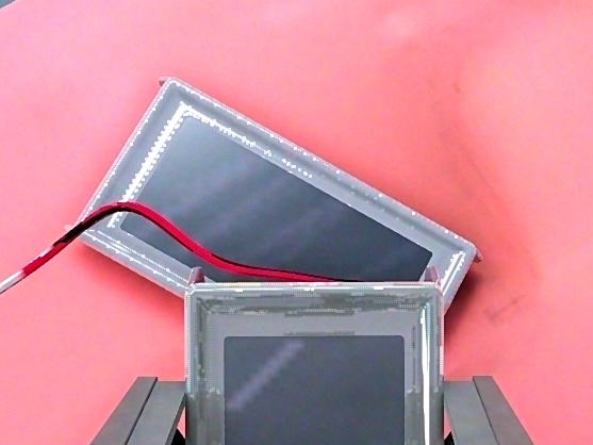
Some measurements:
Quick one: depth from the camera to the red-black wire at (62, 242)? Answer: 189 mm
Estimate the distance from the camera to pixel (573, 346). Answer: 248 mm
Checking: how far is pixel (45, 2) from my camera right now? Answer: 261 mm
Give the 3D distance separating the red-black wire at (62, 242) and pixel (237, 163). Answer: 67 mm
